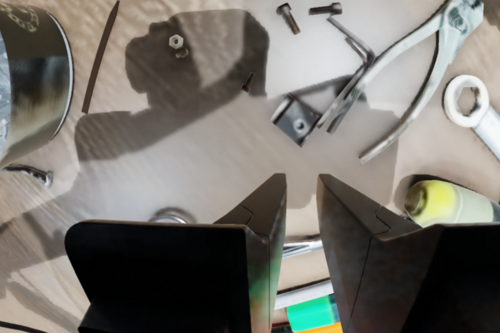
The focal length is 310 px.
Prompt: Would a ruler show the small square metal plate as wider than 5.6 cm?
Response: No.

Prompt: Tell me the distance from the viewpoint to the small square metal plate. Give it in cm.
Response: 16.2 cm.

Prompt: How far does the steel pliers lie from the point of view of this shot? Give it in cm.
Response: 13.5 cm.

